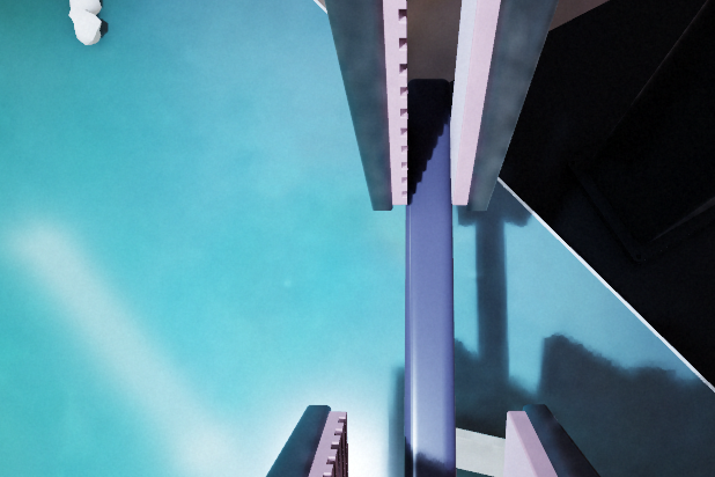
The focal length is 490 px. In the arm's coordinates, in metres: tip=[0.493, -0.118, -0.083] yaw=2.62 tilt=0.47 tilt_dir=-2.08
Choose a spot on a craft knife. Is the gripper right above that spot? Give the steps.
Craft knife: at (422, 257)
Going straight down, the gripper lands at: (425, 458)
Offset right in the picture ~ -0.001 m
Offset up in the picture ~ 0.040 m
Picture right, in the arm's axes = (cos(yaw), sin(yaw)) = (cos(2.62), sin(2.62)) = (-0.867, 0.498)
Picture up, in the arm's axes = (-sin(yaw), cos(yaw)) = (-0.498, -0.867)
Move = offset right * picture right + offset up * picture up = -0.001 * (-0.867, 0.498) + 0.040 * (-0.498, -0.867) = (-0.019, -0.035) m
New position = tip + move = (0.493, -0.118) + (-0.019, -0.035) = (0.474, -0.153) m
Length of the move = sqrt((-0.019)**2 + (-0.035)**2) = 0.040 m
Lined up (within 0.02 m)? 0.040 >= 0.02, so no
